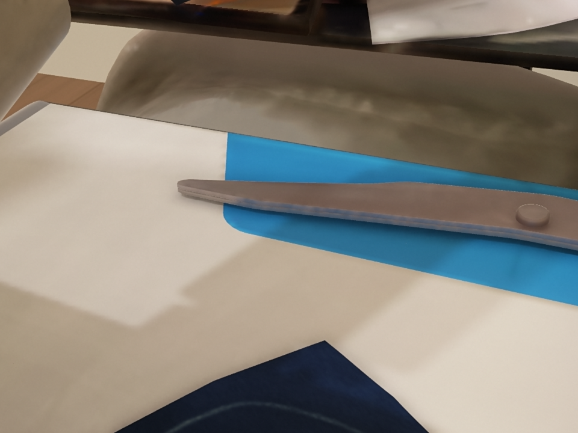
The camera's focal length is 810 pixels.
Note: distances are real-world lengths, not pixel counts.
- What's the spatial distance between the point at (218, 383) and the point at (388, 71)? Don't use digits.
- three hundred sixty-four millimetres
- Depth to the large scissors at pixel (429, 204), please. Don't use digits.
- two hundred fifty-nine millimetres
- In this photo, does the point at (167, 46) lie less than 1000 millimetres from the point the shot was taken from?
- yes
